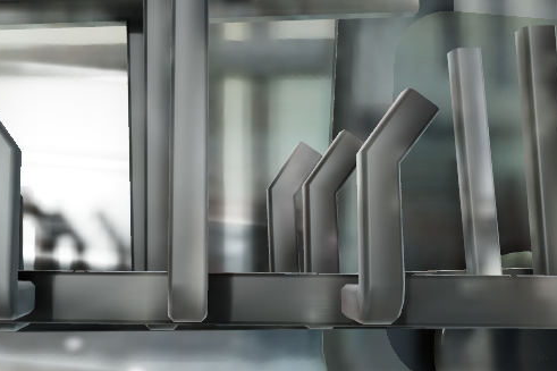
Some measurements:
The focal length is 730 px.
Q1. So is pixel column 523, row 281 left of the fingers, or right of them?
A1. Right

Q2. Report the distance pixel column 523, row 281 lies ahead of the fingertips along the gripper's heading. In centimeters, please.
A2. 11.3 cm

Q3. Find the distance between pixel column 188, row 184 and the camera. In centimeters, please.
A3. 18.9 cm

